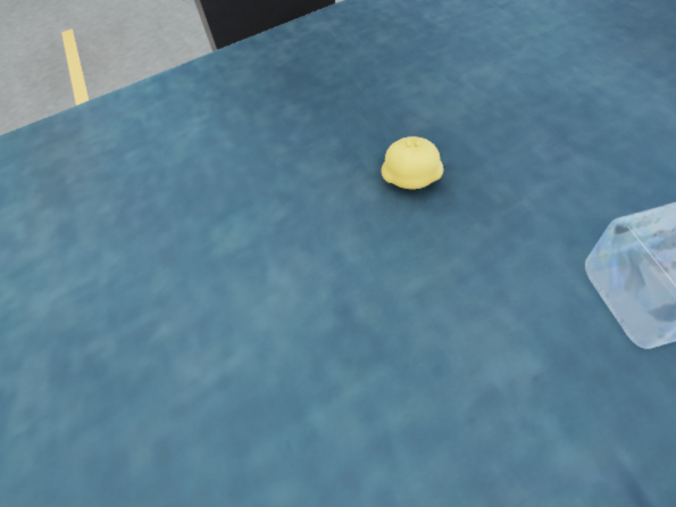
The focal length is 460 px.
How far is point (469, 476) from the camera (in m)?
0.185
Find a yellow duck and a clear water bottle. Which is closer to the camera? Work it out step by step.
Yellow duck: at (419, 163), depth ~ 25.6 cm
Clear water bottle: at (675, 258), depth ~ 18.2 cm
Compare the depths: 18.2 < 25.6
Answer: clear water bottle
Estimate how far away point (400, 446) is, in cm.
19.4
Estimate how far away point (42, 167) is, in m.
0.323
